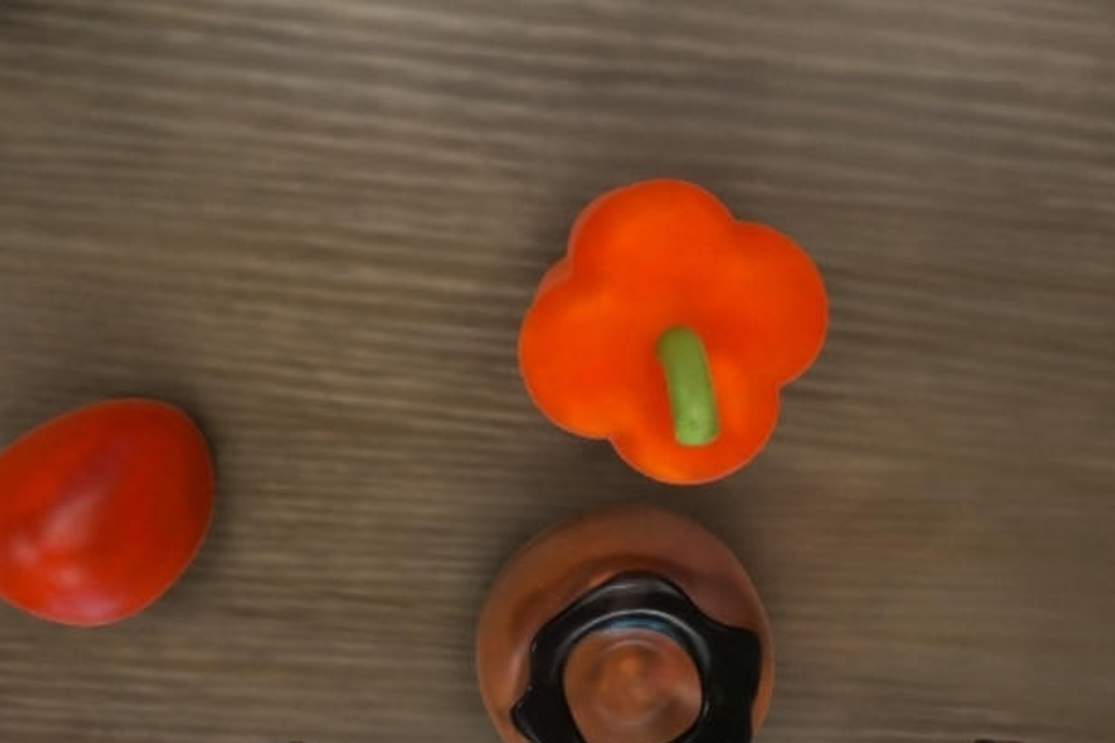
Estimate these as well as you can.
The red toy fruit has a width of 4.8 centimetres.
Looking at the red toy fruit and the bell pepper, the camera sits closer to the bell pepper.
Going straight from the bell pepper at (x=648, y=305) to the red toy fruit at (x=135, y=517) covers 10.6 centimetres.
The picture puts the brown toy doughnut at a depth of 24.5 centimetres.
